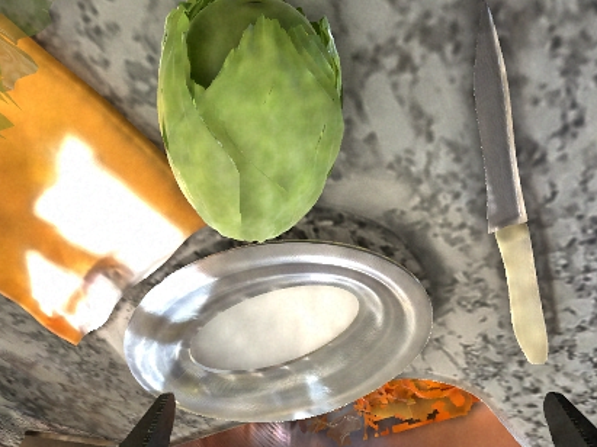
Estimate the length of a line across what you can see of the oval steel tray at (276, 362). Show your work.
Physical span ≈ 18.9 cm
Edges: (126, 330), (431, 330)
Apparent span = 431 - 126 = 305 px
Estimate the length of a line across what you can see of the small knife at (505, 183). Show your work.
Physical span ≈ 1.4 cm
Edges: (486, 186), (519, 181)
Apparent span = √((519 - 486)² + (186 - 181)²) = 33 px
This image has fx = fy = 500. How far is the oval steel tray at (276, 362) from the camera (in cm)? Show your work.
Depth = focal length × physical span / apparent span = 500 × 18.9 / 305 = 31.0 cm
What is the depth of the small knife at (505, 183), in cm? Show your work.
Depth = focal length × physical span / apparent span = 500 × 1.4 / 33 = 21.2 cm
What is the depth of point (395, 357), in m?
0.295
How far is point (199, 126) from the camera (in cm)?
16.4
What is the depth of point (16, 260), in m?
0.304
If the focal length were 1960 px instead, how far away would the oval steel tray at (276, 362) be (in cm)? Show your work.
Depth = focal length × physical span / apparent span = 1960 × 18.9 / 305 = 121.5 cm
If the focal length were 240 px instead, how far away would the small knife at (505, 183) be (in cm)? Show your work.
Depth = focal length × physical span / apparent span = 240 × 1.4 / 33 = 10.2 cm
